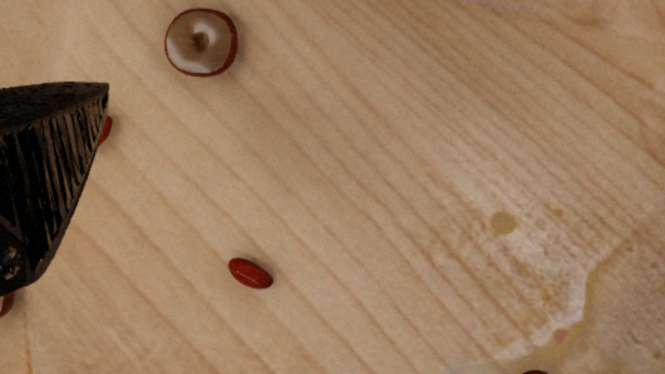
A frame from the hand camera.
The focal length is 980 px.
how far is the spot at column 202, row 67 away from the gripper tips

44mm

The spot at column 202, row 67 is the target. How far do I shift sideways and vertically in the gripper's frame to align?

right 9mm, down 11mm

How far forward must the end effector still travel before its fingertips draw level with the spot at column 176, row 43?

42mm

